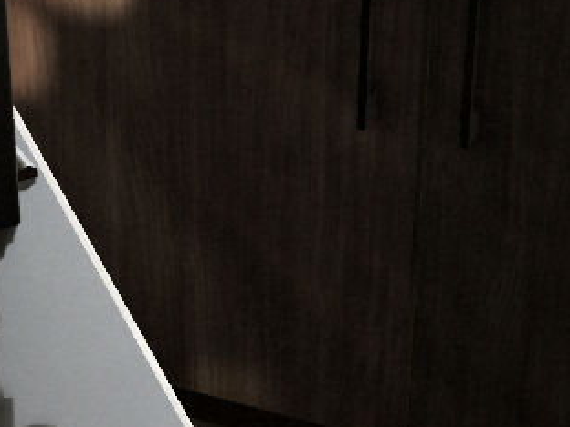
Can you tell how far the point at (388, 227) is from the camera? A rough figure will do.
It's roughly 2.8 meters from the lens.

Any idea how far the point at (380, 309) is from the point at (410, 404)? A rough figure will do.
Around 0.2 meters.

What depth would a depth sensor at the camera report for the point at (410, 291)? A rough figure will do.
Roughly 2.9 meters from the viewpoint.

